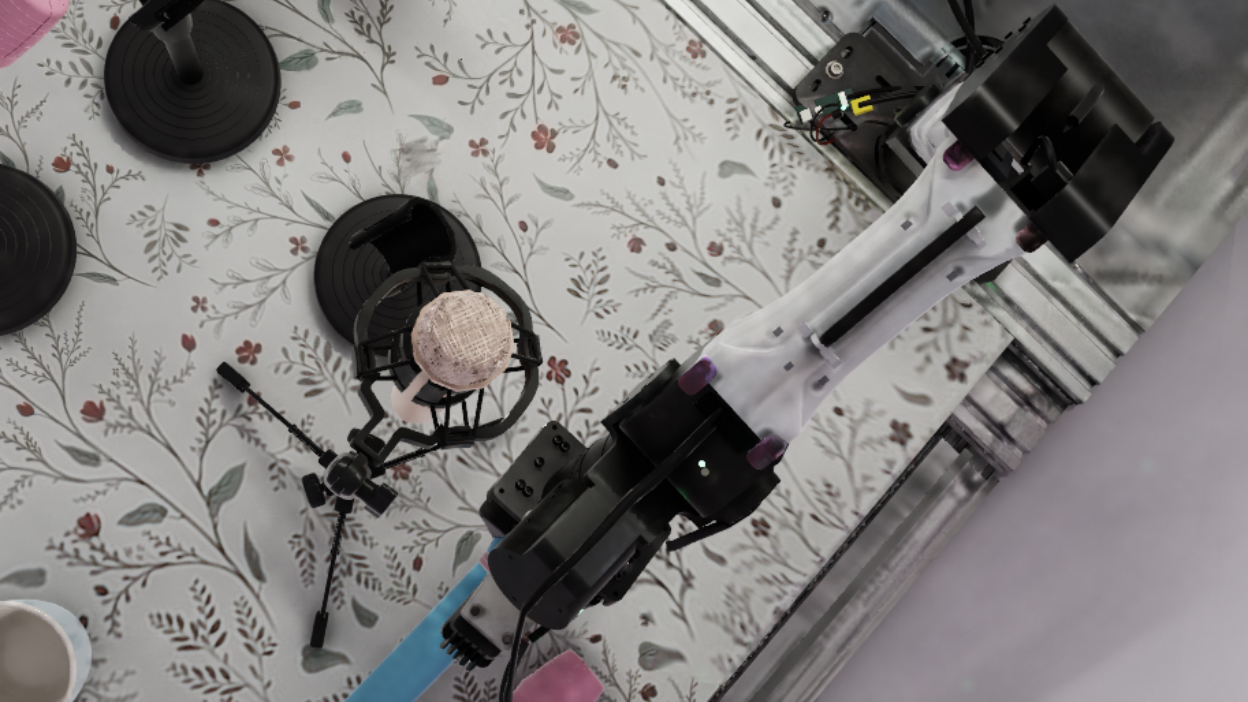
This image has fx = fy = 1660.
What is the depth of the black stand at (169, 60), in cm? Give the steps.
Actual size ≈ 10.7 cm
Opposite edges: (109, 107), (237, 8)
Size in pixels = √((237 − 109)² + (107 − 8)²) = 162 px
Depth = focal length × actual size ÷ size in pixels = 1660 × 10.7 ÷ 162 = 109.6 cm
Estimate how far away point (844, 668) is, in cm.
120.1
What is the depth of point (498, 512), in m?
1.012
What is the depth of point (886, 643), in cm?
116.8
